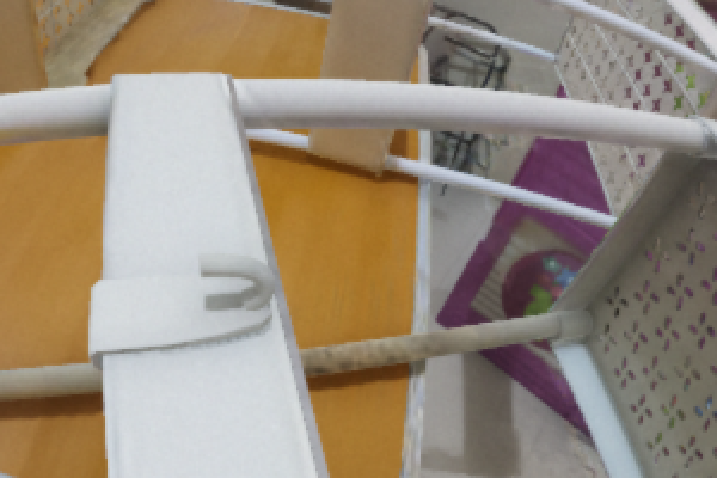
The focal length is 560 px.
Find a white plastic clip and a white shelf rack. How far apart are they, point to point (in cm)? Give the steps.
White plastic clip: at (201, 311), depth ≈ 10.5 cm
White shelf rack: at (383, 39), depth ≈ 34.1 cm
Gap across the image ≈ 19.1 cm
Depth gap = 34.1 − 10.5 = 23.6 cm
Straight-line distance = √(gap across the image² + depth gap²) = √(19.1² + 23.6²) = 30.4 cm
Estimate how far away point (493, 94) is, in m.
0.18
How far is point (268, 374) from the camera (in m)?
0.10
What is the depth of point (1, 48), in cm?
38.4
